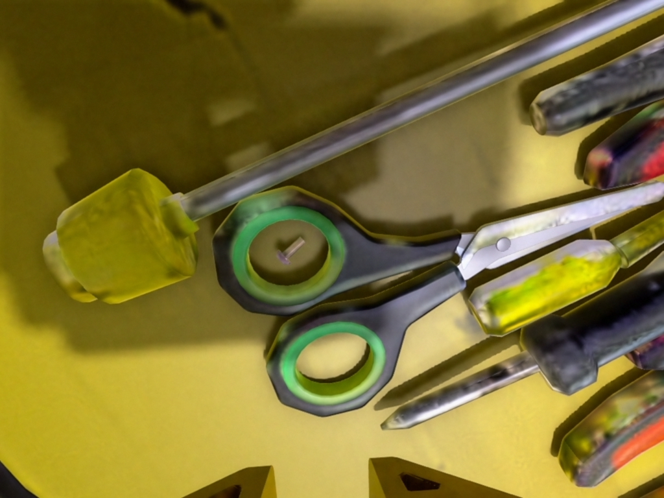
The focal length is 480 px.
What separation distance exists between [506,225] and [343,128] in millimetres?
55

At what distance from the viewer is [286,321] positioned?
0.141 metres

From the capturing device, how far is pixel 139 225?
101mm

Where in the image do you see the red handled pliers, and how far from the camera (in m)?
(629,157), 0.121 m

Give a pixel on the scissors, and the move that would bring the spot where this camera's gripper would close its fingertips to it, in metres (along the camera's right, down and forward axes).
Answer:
(365, 316), offset (0.011, -0.025, 0.047)

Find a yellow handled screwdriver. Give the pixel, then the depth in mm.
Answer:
(584, 268), 129 mm

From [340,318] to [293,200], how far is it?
37 mm

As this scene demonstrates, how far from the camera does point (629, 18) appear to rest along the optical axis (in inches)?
4.31

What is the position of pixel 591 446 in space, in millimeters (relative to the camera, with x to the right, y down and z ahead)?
(83, 63, 154)

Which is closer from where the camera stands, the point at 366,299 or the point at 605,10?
the point at 605,10

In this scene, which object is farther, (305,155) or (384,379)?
(384,379)

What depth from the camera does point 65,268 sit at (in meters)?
0.107

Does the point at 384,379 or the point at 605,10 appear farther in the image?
the point at 384,379

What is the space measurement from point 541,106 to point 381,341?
7.5 cm

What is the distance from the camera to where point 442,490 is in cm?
7.2

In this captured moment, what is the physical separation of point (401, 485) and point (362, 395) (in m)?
0.072

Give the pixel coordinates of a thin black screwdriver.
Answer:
(646, 73)

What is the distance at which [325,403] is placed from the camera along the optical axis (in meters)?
0.145

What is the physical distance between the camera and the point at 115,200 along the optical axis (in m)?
0.103

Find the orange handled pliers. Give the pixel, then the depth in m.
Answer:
[621, 422], 0.151 m

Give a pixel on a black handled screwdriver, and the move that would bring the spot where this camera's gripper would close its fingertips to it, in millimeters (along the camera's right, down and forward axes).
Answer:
[639, 316], offset (85, -26, 40)

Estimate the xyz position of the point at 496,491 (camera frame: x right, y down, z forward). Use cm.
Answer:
(2.4, 3.6, 7.1)

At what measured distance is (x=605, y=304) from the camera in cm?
13.4
